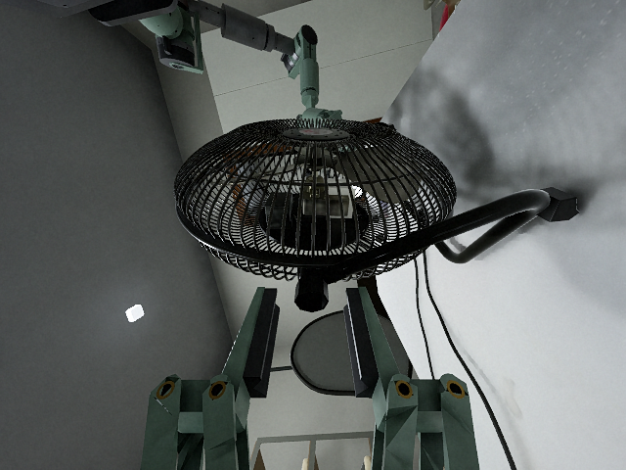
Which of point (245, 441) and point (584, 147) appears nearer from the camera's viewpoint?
point (245, 441)

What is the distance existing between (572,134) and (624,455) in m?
0.181

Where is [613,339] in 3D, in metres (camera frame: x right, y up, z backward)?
(0.162, -0.056, -0.114)

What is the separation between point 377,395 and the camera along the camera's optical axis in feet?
0.302

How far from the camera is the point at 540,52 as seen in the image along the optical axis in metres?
0.126

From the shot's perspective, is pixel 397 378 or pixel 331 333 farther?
pixel 331 333

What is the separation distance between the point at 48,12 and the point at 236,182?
0.505 meters

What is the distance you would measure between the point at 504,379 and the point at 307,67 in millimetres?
832

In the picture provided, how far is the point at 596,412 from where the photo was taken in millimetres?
129

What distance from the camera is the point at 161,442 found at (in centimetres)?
6.8

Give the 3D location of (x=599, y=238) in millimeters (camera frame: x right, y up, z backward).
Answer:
(152, -2, -113)

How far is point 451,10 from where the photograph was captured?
3.470 feet

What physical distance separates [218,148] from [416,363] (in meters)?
0.618

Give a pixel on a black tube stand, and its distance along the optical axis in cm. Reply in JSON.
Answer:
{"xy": [517, 210], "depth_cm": 11.5}

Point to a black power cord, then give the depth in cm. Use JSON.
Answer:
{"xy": [424, 263], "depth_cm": 34.7}

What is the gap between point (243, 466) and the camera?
3.27 inches

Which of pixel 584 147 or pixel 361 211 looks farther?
pixel 361 211

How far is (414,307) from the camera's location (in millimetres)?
462

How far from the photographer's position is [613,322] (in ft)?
0.370
